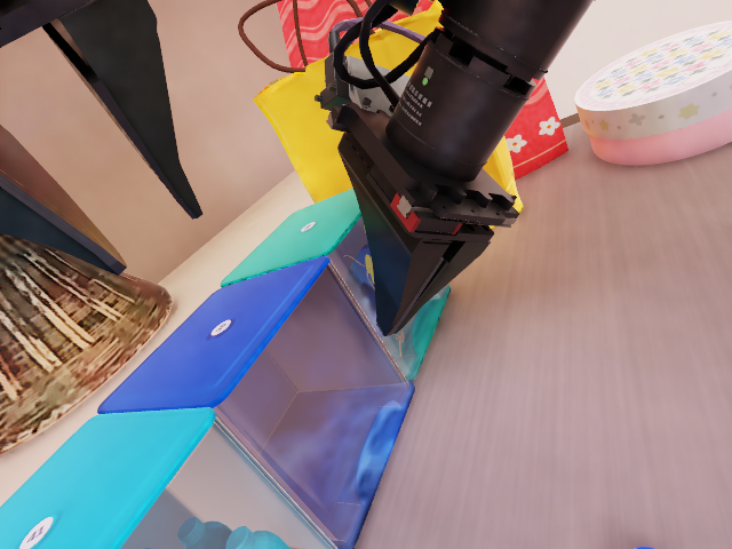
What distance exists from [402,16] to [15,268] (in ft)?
1.677

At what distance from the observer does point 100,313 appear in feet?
1.692

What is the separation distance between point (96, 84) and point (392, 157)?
0.127 metres

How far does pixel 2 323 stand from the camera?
466 millimetres

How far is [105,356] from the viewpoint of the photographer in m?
0.490

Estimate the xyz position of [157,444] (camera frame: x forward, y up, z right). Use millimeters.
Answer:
(181, -70, -86)

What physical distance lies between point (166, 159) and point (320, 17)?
1.487 ft

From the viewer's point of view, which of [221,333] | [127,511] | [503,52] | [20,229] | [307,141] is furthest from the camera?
[307,141]

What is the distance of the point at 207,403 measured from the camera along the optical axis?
189mm

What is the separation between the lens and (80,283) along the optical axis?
52.9 centimetres

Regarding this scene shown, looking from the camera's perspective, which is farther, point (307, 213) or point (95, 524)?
point (307, 213)

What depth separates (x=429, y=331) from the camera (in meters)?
0.357

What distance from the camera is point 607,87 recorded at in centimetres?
46.0

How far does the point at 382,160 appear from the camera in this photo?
21.9cm

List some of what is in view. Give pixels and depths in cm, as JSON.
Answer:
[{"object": "round floral tin", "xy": [658, 88], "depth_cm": 38.9}, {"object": "dark blue storage box", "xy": [325, 426], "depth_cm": 23.5}]

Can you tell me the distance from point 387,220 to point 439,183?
0.036 m

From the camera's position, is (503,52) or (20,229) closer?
(20,229)

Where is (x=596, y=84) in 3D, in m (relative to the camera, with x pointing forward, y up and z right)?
(0.489, 0.213, 0.258)
